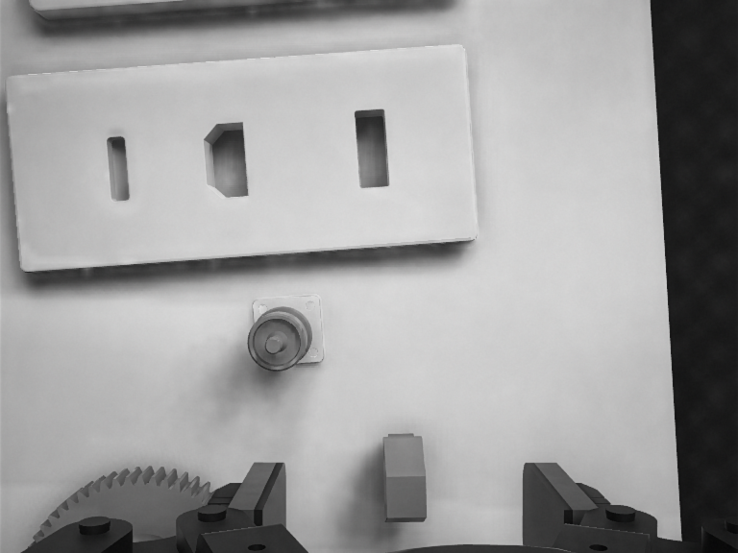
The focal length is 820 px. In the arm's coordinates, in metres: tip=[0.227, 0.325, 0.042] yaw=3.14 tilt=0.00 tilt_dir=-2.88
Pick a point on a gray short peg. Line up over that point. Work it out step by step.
Gray short peg: pixel (405, 492)
Going straight down, the gripper lands at: (403, 497)
Offset right in the image ≈ 0.000 m
Offset up in the image ≈ 0.001 m
Image right, in the arm's axes = (cos(yaw), sin(yaw)) = (cos(3.14), sin(3.14)) = (-1.000, 0.002)
Image up, in the arm's axes = (-sin(yaw), cos(yaw)) = (-0.002, -1.000)
Move = offset right × image right + offset up × image up = 0.000 × (-1.000, 0.002) + 0.001 × (-0.002, -1.000) = (0.000, -0.001) m
New position = tip + move = (0.227, 0.325) + (0.000, -0.001) = (0.227, 0.324) m
Distance to move = √(0.000² + (-0.001)²) = 0.001 m
Already lined up (within 0.02 m)? 0.001 < 0.02, so yes
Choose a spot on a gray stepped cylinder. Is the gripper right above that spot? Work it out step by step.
Gray stepped cylinder: pixel (288, 326)
Going straight down, the gripper lands at: (403, 497)
Offset right in the image ≈ -0.027 m
Offset up in the image ≈ 0.040 m
Image right, in the arm's axes = (cos(yaw), sin(yaw)) = (cos(3.14), sin(3.14)) = (-1.000, 0.002)
Image up, in the arm's axes = (-sin(yaw), cos(yaw)) = (-0.002, -1.000)
Move = offset right × image right + offset up × image up = -0.027 × (-1.000, 0.002) + 0.040 × (-0.002, -1.000) = (0.027, -0.040) m
New position = tip + move = (0.227, 0.325) + (0.027, -0.040) = (0.254, 0.285) m
Distance to move = √(0.027² + (-0.040)²) = 0.048 m
Lined up (within 0.02 m)? 0.048 ≥ 0.02, so no
